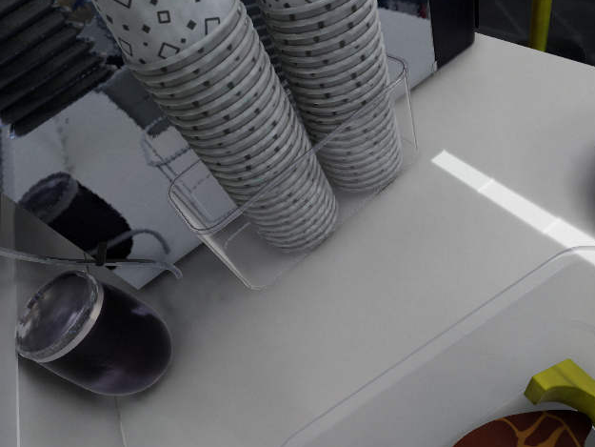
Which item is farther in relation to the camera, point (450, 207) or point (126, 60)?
point (450, 207)

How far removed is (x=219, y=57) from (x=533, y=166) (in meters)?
0.300

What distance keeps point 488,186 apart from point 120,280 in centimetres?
42.2

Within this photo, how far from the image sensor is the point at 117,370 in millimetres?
318

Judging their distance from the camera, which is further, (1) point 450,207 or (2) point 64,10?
(1) point 450,207

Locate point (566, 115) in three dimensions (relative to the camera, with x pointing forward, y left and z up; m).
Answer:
(0.389, -0.266, 0.106)

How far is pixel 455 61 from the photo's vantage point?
49.7cm

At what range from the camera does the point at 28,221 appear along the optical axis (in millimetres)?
455

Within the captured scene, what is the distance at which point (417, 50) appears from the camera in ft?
1.508

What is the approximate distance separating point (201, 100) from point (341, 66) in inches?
4.55

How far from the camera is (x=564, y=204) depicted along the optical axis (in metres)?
0.336

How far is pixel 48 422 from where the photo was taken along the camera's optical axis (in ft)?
0.942

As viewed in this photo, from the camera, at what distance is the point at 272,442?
1.000ft

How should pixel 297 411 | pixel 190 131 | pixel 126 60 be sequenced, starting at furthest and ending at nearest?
pixel 297 411 > pixel 190 131 > pixel 126 60

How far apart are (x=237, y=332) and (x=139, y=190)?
0.167 m

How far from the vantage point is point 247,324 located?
1.234 feet

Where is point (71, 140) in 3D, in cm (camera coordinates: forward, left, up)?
(32.8, 18.8, 6.9)

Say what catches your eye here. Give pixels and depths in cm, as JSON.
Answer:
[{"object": "yellow toy arch", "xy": [572, 377], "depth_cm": 23.4}, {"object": "dark purple tumbler", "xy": [87, 336], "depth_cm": 29.3}, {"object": "clear cup holder", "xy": [355, 169], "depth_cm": 37.3}]
